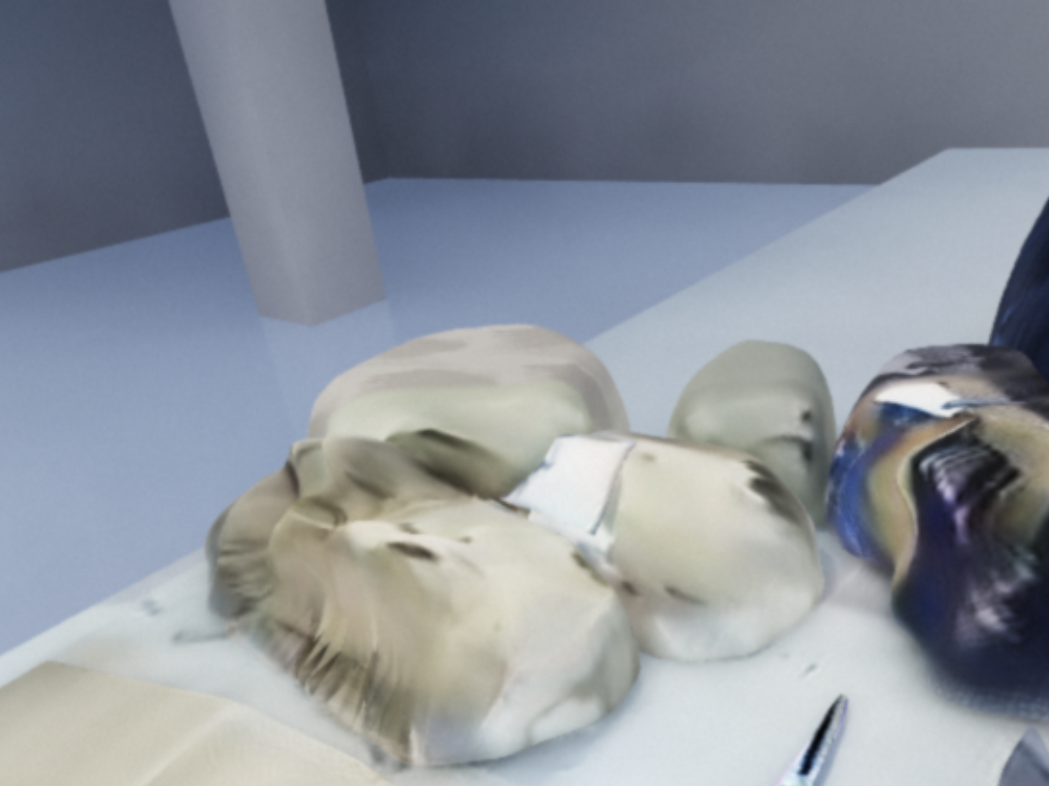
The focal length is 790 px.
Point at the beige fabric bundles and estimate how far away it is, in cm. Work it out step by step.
Location: (300, 565)
Opposite edges: (345, 726), (489, 499)
Apparent size = sqrt((489 - 345)**2 + (726 - 499)**2) = 269 px
Real size ~ 18.4 cm
Distance from the camera = focal length * real size / apparent size = 790 * 18.4 / 269 = 54.0 cm
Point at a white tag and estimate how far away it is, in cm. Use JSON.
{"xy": [554, 489], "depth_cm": 57.1}
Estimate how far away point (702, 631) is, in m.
0.519
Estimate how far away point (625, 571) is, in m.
0.540
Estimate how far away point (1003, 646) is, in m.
0.446
